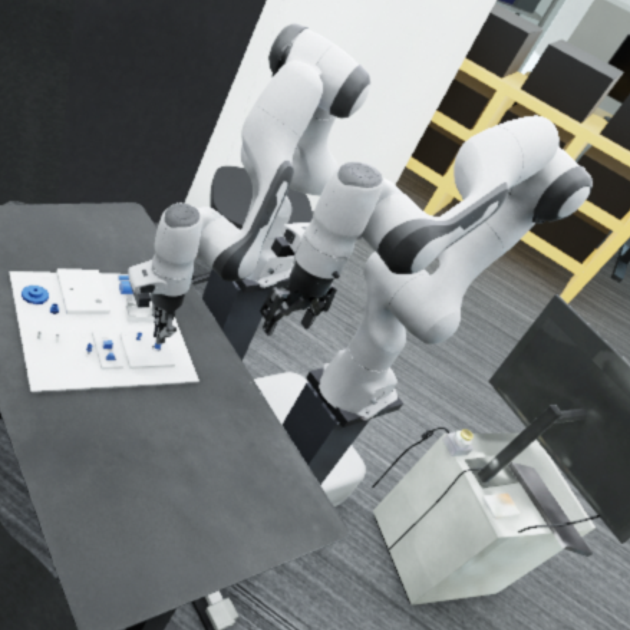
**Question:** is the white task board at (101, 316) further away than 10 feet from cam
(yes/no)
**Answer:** no

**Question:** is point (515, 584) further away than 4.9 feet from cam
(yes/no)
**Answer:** yes

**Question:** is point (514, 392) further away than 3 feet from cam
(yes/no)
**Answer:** yes

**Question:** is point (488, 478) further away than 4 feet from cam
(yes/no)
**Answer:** yes

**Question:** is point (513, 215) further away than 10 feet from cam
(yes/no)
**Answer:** no

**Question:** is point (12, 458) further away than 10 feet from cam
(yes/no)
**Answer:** no

